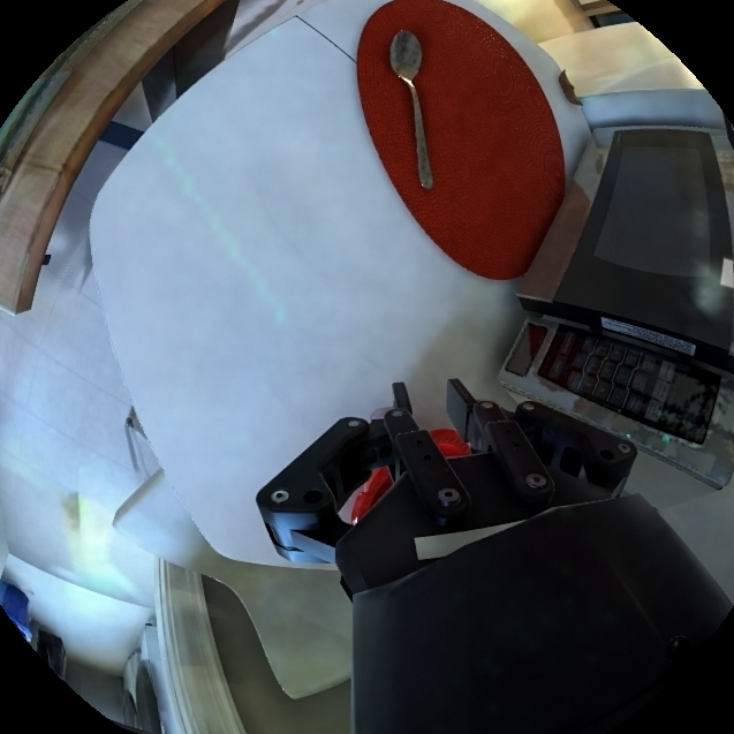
- depth order the red placemat located at (467, 80) vs the surface at (129, 240) - farther: The red placemat located at (467, 80).
- deeper object, the surface at (464, 506) vs the surface at (335, 136): The surface at (335, 136).
- the metal spoon located at (403, 55) depth value: 165 mm.
- 3D dist the red placemat located at (467, 80) to the metal spoon located at (403, 55): 91 mm.
- camera-to-surface at (52, 285) distance: 508 mm.
- the surface at (335, 136) distance from the surface at (256, 456): 262 mm.
